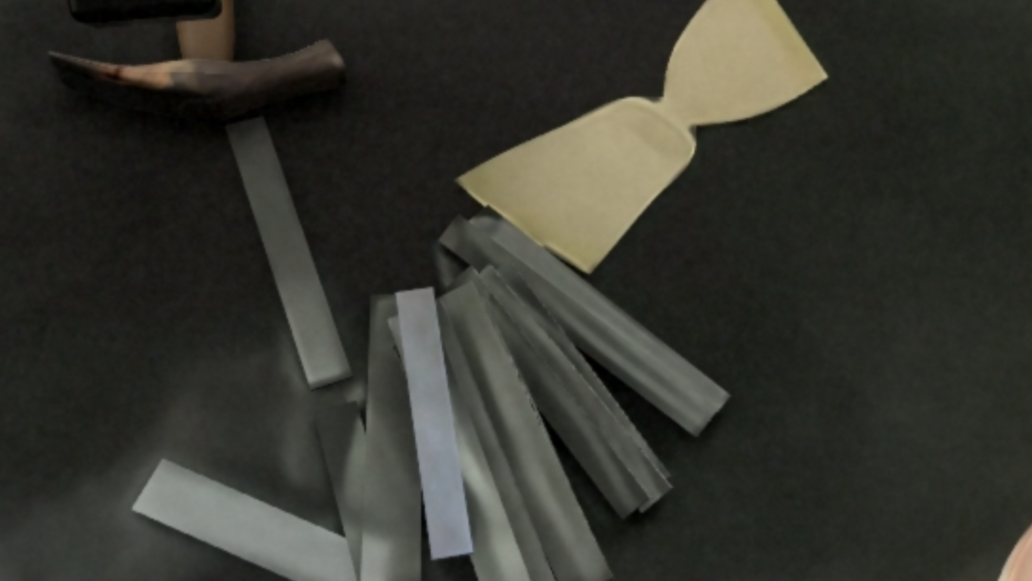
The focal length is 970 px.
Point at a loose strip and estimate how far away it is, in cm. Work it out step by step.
Location: (222, 526)
Opposite edges: (148, 484), (356, 575)
Size in pixels = √((356 − 148)² + (575 − 484)²) = 227 px
True size ≈ 9.0 cm
Depth = focal length × true size ÷ size in pixels = 970 × 9.0 ÷ 227 = 38.5 cm
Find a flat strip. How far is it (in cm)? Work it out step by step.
Location: (439, 420)
Opposite edges: (414, 290), (452, 556)
Size in pixels = √((452 − 414)² + (556 − 290)²) = 269 px
True size ≈ 10.8 cm
Depth = focal length × true size ÷ size in pixels = 970 × 10.8 ÷ 269 = 38.9 cm
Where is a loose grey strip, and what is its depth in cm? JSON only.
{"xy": [321, 337], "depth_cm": 41.3}
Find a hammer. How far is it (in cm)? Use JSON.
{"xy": [207, 88], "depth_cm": 43.3}
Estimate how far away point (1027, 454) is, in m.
0.43
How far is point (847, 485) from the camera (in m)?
0.41
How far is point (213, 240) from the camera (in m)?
0.43
